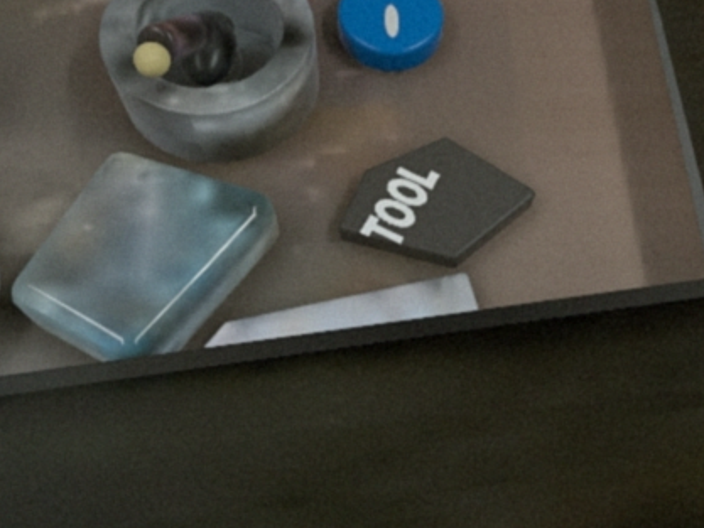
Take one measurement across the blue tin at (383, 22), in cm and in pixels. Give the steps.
Real size ~ 6.0 cm
Opposite edges: (338, 22), (442, 22)
Apparent size = 442 - 338 = 104 px
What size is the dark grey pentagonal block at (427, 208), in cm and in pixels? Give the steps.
Real size ~ 7.5 cm
Opposite edges: (364, 170), (485, 243)
Apparent size = sqrt((485 - 364)**2 + (243 - 170)**2) = 141 px
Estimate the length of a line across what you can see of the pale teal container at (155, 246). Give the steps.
Real size ~ 9.6 cm
Opposite edges: (79, 349), (207, 177)
Apparent size = sqrt((207 - 79)**2 + (349 - 177)**2) = 214 px
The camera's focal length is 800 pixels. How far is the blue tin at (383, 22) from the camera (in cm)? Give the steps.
Depth = focal length * real size / apparent size = 800 * 6.0 / 104 = 46.2 cm
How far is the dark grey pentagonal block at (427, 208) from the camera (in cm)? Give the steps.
Depth = focal length * real size / apparent size = 800 * 7.5 / 141 = 42.6 cm
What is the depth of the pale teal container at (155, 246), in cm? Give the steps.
Depth = focal length * real size / apparent size = 800 * 9.6 / 214 = 35.9 cm
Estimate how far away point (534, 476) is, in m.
0.250
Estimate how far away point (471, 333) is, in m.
0.206
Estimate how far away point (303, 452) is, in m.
0.223
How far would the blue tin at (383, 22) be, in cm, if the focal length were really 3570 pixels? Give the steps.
Depth = focal length * real size / apparent size = 3570 * 6.0 / 104 = 206.0 cm
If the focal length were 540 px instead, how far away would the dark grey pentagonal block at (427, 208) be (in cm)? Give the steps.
Depth = focal length * real size / apparent size = 540 * 7.5 / 141 = 28.7 cm
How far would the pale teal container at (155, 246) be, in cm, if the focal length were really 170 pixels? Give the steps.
Depth = focal length * real size / apparent size = 170 * 9.6 / 214 = 7.6 cm
